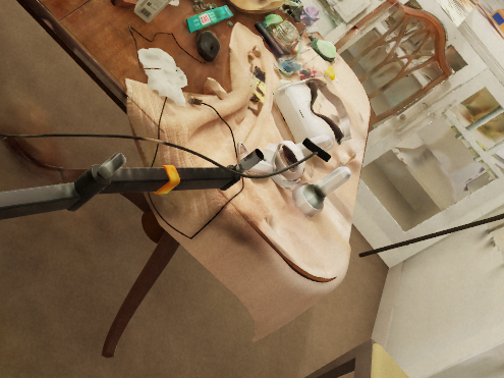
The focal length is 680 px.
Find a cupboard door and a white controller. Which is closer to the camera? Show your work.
Cupboard door: at (448, 111), depth ≈ 302.3 cm
White controller: at (313, 197), depth ≈ 145.3 cm
Depths: 145.3 < 302.3
Closer: white controller
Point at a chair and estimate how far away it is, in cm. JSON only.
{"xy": [438, 33], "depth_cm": 287.0}
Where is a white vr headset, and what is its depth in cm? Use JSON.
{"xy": [298, 110], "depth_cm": 162.2}
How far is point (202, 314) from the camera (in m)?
2.22
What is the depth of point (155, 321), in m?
2.06
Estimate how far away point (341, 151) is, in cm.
178.7
